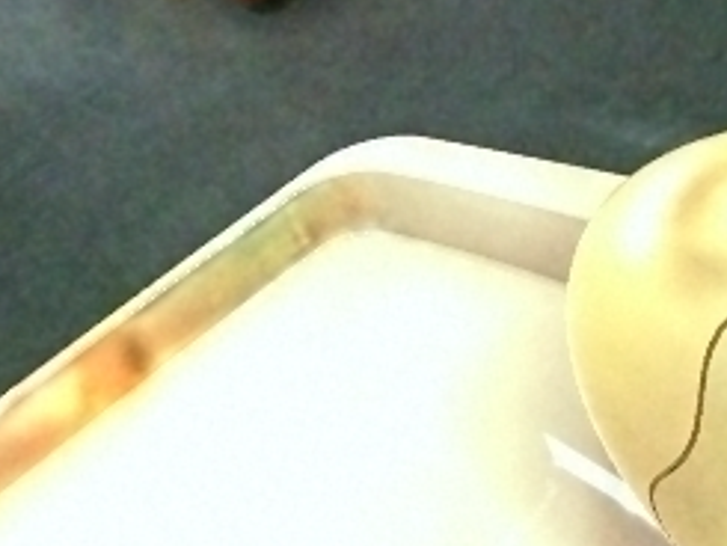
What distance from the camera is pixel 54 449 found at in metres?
0.118

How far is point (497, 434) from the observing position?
0.317ft

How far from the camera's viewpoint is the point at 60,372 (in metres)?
0.119

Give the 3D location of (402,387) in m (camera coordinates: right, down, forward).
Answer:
(0.005, 0.017, 0.107)

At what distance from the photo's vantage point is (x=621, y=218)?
6.6 cm

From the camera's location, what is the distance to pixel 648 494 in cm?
6.1

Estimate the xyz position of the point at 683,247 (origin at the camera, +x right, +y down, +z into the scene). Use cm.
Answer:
(2.5, -0.2, 5.7)

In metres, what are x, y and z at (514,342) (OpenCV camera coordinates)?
(0.022, 0.010, 0.107)

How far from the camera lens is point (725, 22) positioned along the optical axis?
6.27 inches

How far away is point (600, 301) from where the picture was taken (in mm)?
64

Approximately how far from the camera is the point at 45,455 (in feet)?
0.387

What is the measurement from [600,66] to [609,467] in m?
0.104

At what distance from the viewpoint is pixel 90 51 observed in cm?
29.8
